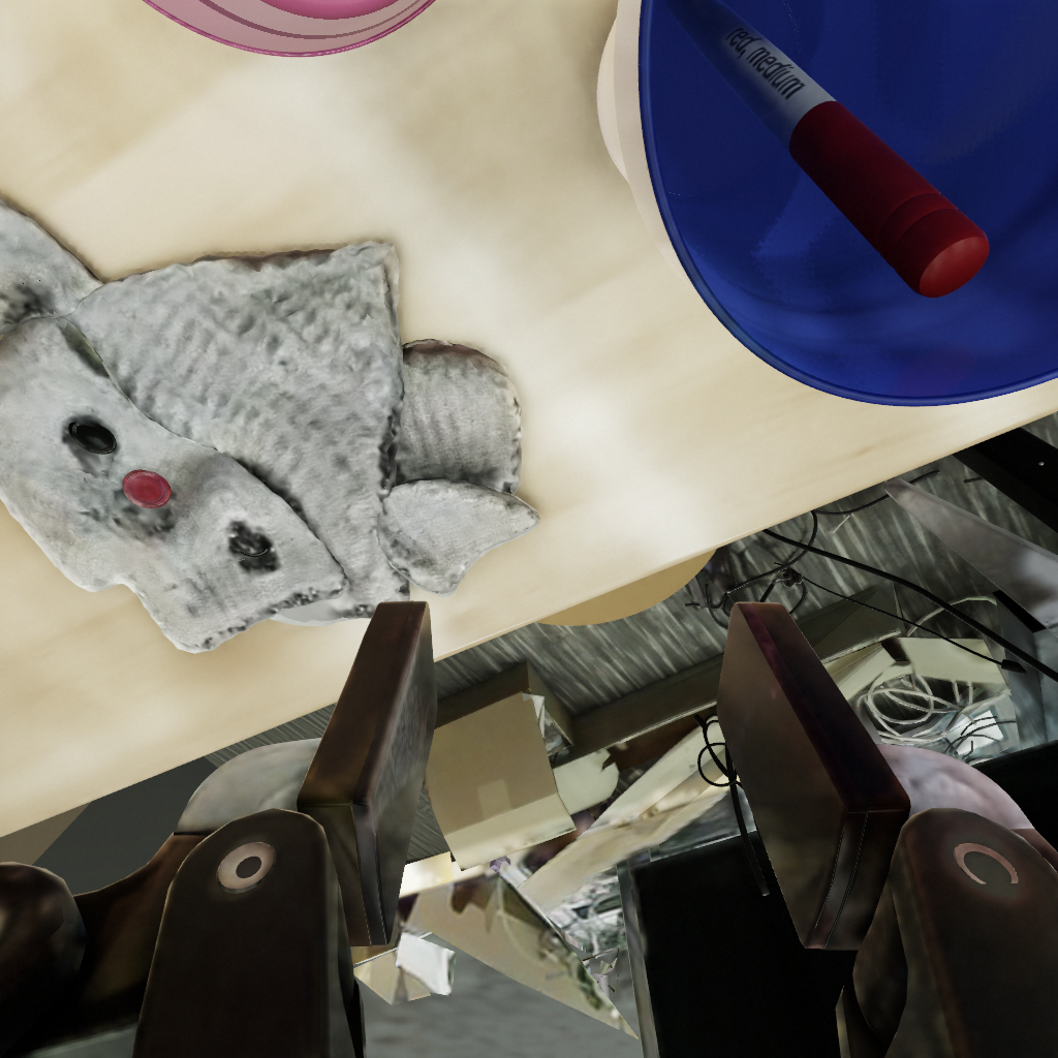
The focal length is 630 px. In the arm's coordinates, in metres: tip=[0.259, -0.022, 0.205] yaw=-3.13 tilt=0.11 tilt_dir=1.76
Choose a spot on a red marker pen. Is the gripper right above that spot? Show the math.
Red marker pen: pixel (712, 23)
Spot straight below the gripper: (539, 347)
Offset right in the image ≈ 0.041 m
Offset up in the image ≈ 0.091 m
Image right, in the arm's axes = (cos(yaw), sin(yaw)) = (cos(-3.13), sin(-3.13)) = (-1.000, -0.012)
Image up, in the arm's axes = (-sin(yaw), cos(yaw)) = (0.012, -1.000)
Move = offset right · image right + offset up · image up = 0.041 · (-1.000, -0.012) + 0.091 · (0.012, -1.000) = (-0.040, -0.091) m
Goal = tip + move = (0.259, -0.022) + (-0.040, -0.091) = (0.219, -0.113) m
Distance to move = √((-0.040)² + (-0.091)²) = 0.099 m
Lined up (within 0.02 m)? 0.099 ≥ 0.02, so no
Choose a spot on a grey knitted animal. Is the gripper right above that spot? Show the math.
Grey knitted animal: pixel (214, 499)
Spot straight below the gripper: (539, 347)
Offset right in the image ≈ -0.131 m
Offset up in the image ≈ -0.058 m
Image right, in the arm's axes = (cos(yaw), sin(yaw)) = (cos(-3.13), sin(-3.13)) = (-1.000, -0.012)
Image up, in the arm's axes = (-sin(yaw), cos(yaw)) = (0.012, -1.000)
Move = offset right · image right + offset up · image up = -0.131 · (-1.000, -0.012) + (-0.058) · (0.012, -1.000) = (0.130, 0.060) m
Goal = tip + move = (0.259, -0.022) + (0.130, 0.060) = (0.389, 0.038) m
Distance to move = √(0.130² + 0.060²) = 0.143 m
Lined up (within 0.02 m)? 0.143 ≥ 0.02, so no
